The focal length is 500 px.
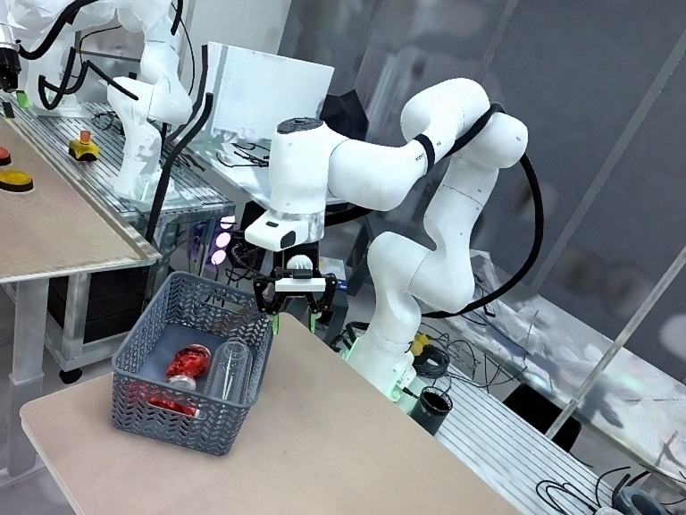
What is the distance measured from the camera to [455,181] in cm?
110.0

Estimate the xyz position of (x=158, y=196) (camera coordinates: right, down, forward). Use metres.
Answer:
(-0.596, -0.198, 1.626)

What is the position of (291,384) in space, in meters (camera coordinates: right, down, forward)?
(-0.105, 0.259, 1.025)

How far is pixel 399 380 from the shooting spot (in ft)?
4.17

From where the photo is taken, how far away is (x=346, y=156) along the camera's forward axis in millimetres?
758

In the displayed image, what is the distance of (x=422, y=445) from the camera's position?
100.2 centimetres

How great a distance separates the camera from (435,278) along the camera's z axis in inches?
43.10

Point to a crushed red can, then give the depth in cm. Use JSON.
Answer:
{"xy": [185, 364], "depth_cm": 91.4}

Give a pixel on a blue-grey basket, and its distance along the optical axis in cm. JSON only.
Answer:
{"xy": [172, 343], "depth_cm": 100.8}

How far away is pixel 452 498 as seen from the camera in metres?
0.91

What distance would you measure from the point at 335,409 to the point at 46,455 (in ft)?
1.63

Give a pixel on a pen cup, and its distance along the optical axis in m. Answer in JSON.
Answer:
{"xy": [425, 415], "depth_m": 1.195}

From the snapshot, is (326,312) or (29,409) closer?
(29,409)

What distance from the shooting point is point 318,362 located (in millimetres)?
1113

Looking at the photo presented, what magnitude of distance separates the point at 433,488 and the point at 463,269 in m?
0.44

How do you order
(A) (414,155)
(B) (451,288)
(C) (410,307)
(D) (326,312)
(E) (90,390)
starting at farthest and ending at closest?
1. (D) (326,312)
2. (C) (410,307)
3. (B) (451,288)
4. (E) (90,390)
5. (A) (414,155)

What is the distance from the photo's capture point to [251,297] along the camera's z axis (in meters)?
1.02

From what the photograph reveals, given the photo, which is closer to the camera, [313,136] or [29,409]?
[313,136]

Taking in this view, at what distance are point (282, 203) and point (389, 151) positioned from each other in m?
0.17

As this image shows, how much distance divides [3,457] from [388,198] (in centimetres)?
157.5
